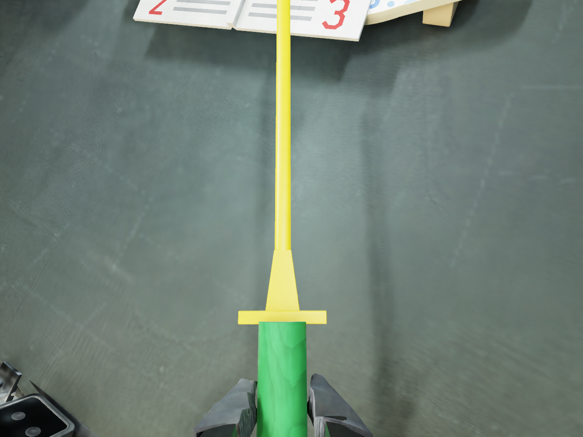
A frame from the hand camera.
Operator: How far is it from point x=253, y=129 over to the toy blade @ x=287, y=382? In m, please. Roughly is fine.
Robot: Around 0.18 metres, point to point.
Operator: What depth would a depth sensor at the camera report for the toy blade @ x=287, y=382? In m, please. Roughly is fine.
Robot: Somewhere near 0.13 metres.
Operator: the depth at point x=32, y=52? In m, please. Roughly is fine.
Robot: It's about 0.35 metres away.
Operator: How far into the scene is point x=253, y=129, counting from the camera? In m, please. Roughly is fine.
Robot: 0.26 metres or so.
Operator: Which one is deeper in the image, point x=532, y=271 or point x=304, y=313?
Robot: I think point x=532, y=271.
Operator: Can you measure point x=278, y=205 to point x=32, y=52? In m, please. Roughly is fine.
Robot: 0.36 metres
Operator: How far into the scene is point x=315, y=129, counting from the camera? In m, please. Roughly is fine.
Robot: Somewhere near 0.25 metres.
